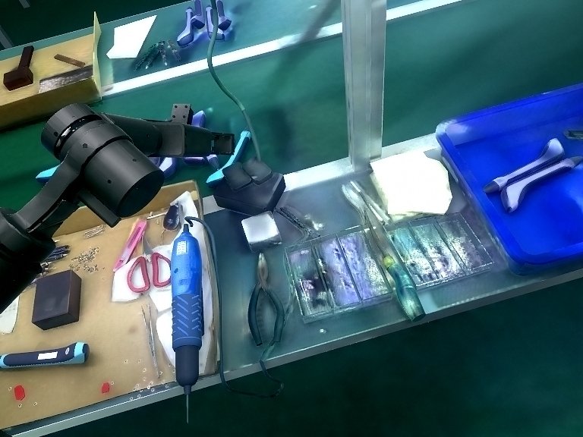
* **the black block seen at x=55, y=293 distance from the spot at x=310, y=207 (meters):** 0.435
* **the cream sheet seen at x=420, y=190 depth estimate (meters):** 0.748
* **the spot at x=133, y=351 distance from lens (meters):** 0.669
